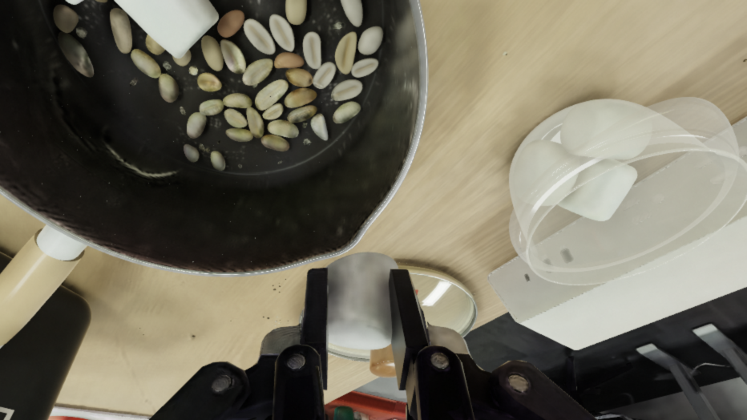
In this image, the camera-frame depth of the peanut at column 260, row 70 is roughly 173 millimeters.
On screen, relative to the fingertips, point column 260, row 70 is higher.
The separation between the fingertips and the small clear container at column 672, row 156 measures 179 millimeters.
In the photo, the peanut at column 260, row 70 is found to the left of the gripper.
